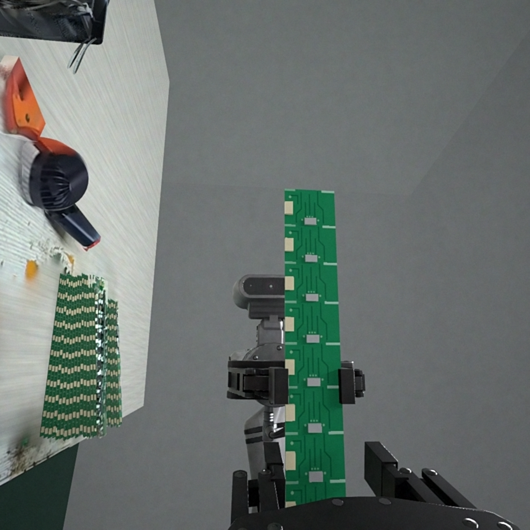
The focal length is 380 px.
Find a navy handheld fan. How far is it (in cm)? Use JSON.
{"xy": [46, 163], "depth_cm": 48.1}
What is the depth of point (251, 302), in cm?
39.0
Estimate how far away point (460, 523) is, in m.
0.12
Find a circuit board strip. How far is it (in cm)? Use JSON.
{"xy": [313, 314], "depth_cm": 20.9}
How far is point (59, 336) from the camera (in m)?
0.59
